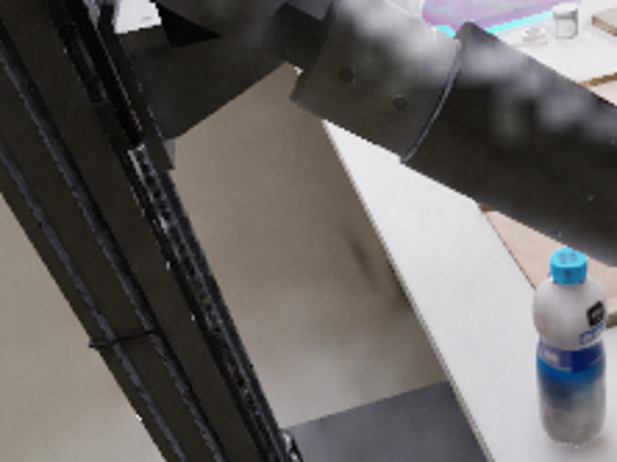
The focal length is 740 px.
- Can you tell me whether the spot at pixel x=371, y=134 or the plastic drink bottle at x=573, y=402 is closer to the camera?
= spot at pixel x=371, y=134
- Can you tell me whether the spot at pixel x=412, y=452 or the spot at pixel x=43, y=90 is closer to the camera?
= spot at pixel x=43, y=90
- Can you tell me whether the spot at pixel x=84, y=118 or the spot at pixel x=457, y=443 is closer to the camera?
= spot at pixel x=84, y=118
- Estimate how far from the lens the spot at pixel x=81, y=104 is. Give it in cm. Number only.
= 65.4
